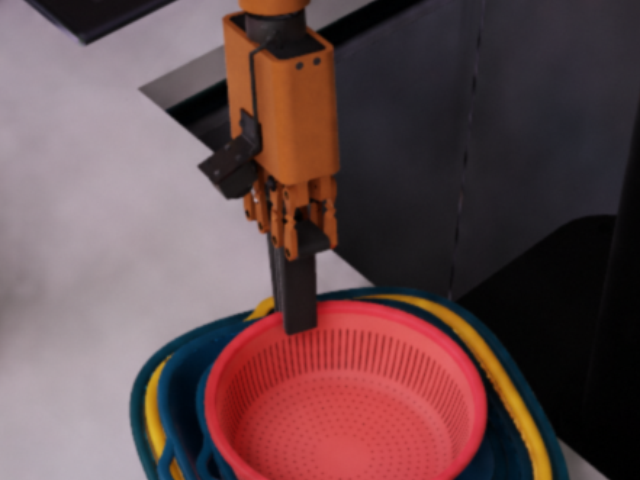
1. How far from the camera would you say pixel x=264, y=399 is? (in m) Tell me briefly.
Pixel x=264, y=399 is at a depth of 1.44 m.
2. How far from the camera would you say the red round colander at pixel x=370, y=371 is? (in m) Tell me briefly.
The red round colander at pixel x=370, y=371 is at a depth of 1.46 m.
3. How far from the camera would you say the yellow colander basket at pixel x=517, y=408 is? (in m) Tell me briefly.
The yellow colander basket at pixel x=517, y=408 is at a depth of 1.42 m.
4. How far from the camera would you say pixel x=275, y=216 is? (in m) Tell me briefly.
Pixel x=275, y=216 is at a depth of 1.38 m.
